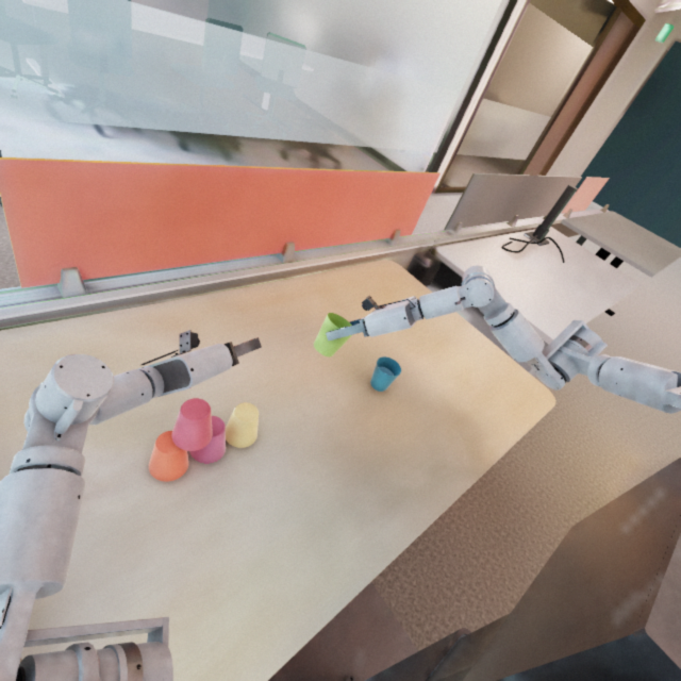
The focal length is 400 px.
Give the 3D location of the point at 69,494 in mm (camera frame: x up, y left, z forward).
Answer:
(-145, 256, 379)

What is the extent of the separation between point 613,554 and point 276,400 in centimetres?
79.0

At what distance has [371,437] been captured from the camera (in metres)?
1.04

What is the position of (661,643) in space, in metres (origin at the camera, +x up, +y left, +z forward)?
(-0.173, -0.184, 0.229)

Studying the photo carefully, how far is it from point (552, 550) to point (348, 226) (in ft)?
5.68

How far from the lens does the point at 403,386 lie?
4.028 feet

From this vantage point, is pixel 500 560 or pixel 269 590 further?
pixel 500 560

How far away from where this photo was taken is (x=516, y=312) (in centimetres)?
84.3

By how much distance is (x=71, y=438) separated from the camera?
0.43m

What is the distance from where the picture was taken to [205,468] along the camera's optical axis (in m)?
0.84

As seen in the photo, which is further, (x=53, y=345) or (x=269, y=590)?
(x=53, y=345)

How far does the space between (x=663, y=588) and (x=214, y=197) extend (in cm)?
115.8

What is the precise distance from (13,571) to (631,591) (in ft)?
1.53

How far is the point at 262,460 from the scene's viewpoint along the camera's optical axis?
2.949ft

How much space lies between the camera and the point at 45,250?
921 mm

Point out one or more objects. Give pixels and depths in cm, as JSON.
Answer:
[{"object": "yellow plastic cup", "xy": [243, 422], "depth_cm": 86.0}, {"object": "orange-red plastic cup", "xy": [169, 468], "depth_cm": 77.8}, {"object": "blue plastic cup", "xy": [383, 377], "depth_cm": 112.8}, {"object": "pinkish-red plastic cup", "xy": [190, 417], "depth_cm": 73.1}, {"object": "green plastic cup", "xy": [321, 348], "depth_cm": 91.8}]

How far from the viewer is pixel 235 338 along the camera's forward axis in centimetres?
115.1

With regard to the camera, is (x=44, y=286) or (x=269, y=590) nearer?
(x=269, y=590)
